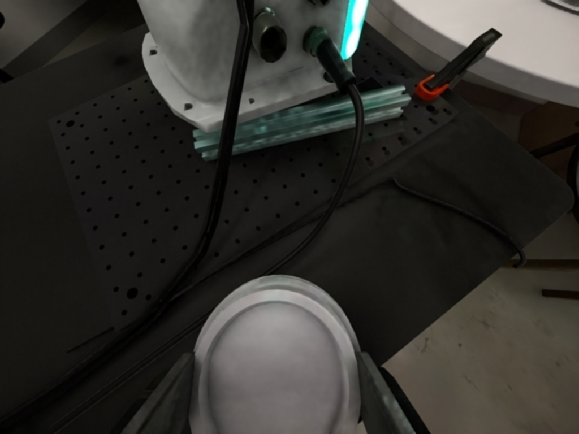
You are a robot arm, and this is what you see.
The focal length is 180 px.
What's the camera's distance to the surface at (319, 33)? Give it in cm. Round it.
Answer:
It's 14 centimetres away.
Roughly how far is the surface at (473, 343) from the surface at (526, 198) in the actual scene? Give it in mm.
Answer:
~1015 millimetres
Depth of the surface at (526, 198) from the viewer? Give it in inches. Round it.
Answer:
The surface at (526, 198) sits about 8 inches away.
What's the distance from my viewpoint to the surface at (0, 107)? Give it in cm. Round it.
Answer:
Close to 27 centimetres.
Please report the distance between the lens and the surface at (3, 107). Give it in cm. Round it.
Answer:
Estimated at 27 centimetres.
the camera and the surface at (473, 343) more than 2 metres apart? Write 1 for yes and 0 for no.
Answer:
0
